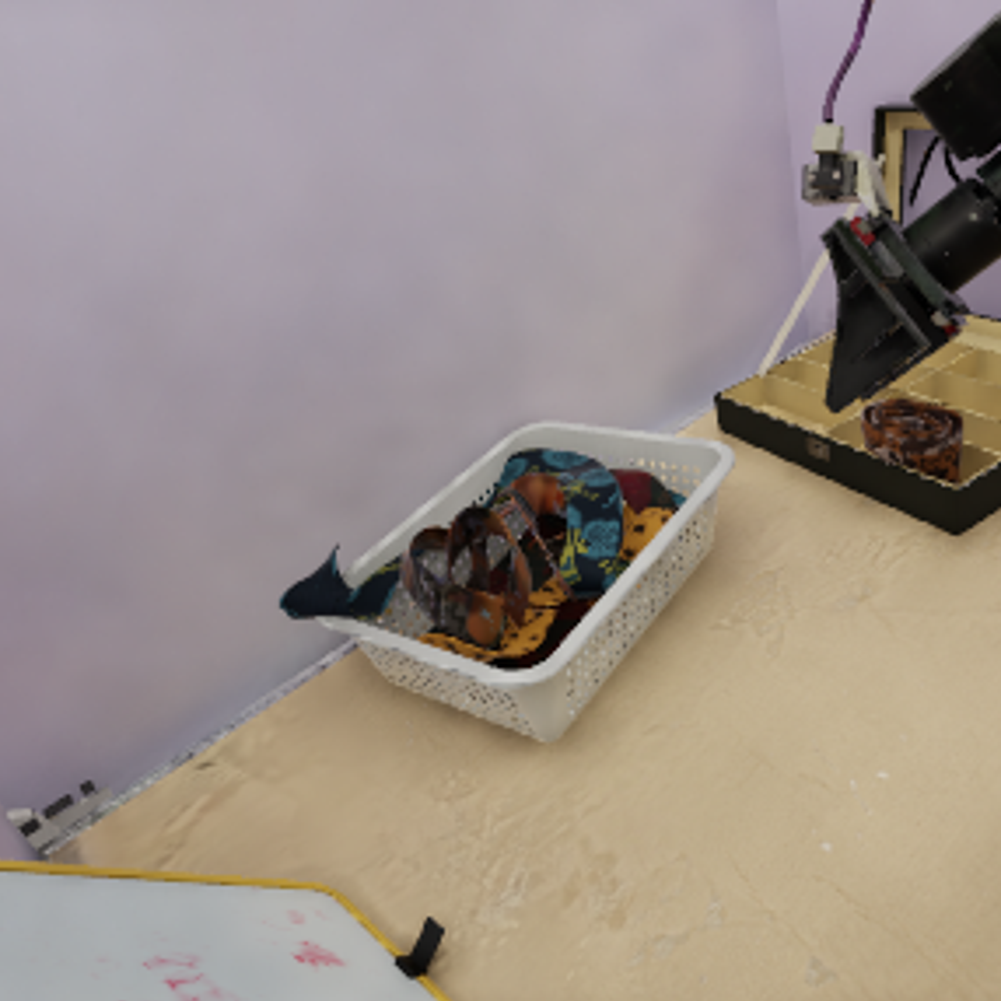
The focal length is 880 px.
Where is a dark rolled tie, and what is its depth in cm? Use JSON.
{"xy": [911, 446], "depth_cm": 80.9}
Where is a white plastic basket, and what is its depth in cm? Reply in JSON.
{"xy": [540, 708], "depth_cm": 66.9}
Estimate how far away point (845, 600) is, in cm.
76.8
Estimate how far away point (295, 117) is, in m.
0.740
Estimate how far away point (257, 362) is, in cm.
77.7
